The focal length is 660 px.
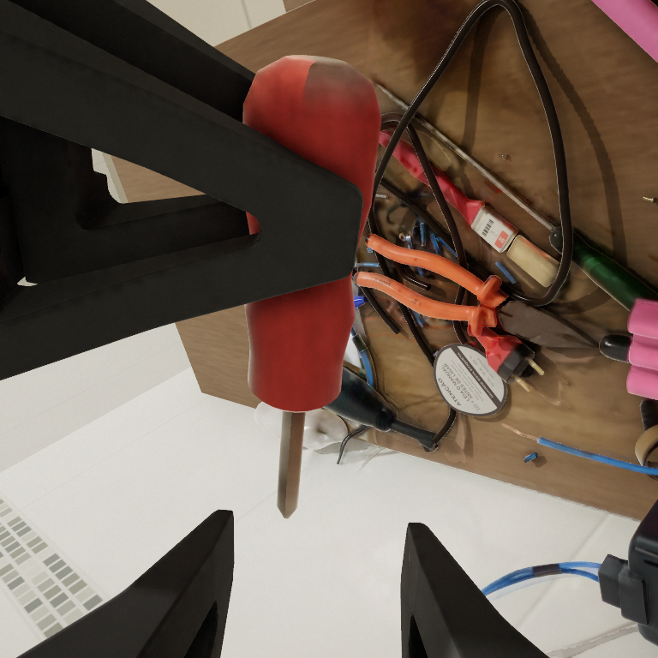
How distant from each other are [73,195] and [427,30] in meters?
0.42

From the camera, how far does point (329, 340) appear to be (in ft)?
0.39

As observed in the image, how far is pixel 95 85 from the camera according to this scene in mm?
87

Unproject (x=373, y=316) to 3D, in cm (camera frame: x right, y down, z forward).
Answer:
(4.6, -1.3, 66.9)

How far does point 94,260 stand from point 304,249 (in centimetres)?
5.9

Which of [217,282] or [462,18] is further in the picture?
[462,18]

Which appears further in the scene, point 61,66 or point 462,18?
point 462,18

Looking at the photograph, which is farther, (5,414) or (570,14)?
(5,414)

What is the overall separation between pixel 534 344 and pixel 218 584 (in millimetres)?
475

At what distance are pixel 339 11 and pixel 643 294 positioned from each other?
0.32 metres

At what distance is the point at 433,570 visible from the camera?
3.56 inches

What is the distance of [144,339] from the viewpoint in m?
1.46

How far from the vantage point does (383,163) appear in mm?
524

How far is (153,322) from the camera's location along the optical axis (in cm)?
10.7

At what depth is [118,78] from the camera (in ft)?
0.29

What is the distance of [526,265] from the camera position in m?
0.50

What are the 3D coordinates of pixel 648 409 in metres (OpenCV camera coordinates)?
(0.227, 0.057, 0.468)

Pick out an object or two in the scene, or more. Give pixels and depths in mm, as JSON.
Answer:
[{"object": "short red screwdriver", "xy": [278, 370], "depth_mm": 121}, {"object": "oval product tag", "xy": [473, 397], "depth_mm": 603}, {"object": "large black transformer", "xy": [624, 580], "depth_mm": 399}, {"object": "black power cord", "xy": [559, 147], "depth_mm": 422}, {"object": "orange pliers", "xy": [402, 293], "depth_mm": 566}, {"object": "paintbrush", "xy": [499, 233], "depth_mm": 501}]
